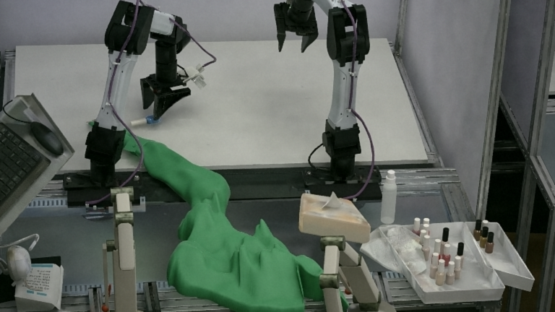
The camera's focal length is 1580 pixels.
- viewer distance to the spot at pixel (x=553, y=42): 4.1 m
- range the spray bottle at pixel (x=390, y=186) to the spot at pixel (x=321, y=23): 1.0 m
- the spot at pixel (x=479, y=97) distance from lens: 3.9 m
- distance camera to the spray bottle at pixel (x=390, y=186): 3.9 m
